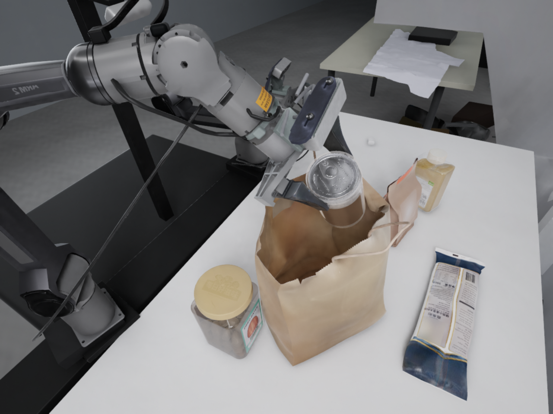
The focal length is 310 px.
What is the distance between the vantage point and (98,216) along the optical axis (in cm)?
93.3

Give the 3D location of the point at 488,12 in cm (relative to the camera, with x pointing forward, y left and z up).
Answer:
(100.7, -68.5, 62.9)

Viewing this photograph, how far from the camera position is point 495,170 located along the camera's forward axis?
925 millimetres

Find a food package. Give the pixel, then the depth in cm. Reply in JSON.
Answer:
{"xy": [439, 349], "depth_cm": 53.3}

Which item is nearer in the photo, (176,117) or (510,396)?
(176,117)

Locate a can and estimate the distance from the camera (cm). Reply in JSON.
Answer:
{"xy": [324, 181], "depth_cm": 40.5}

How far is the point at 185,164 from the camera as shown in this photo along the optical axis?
3.648 feet

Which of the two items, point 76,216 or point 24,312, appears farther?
point 76,216

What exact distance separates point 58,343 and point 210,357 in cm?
27.2

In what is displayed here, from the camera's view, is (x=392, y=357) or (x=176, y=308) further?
(x=176, y=308)

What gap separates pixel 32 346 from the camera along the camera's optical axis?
1.356 metres

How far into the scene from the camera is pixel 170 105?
2.999ft

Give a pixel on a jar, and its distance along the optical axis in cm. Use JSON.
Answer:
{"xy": [226, 312], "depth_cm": 46.0}

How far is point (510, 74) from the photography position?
1.054 m

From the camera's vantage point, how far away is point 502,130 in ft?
3.786

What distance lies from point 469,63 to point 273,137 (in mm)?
1657

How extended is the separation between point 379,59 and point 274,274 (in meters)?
1.445

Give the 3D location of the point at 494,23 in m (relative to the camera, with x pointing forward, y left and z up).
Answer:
(1.012, -0.707, 0.599)

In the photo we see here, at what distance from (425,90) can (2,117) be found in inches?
59.93

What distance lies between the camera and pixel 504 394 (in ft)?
1.660
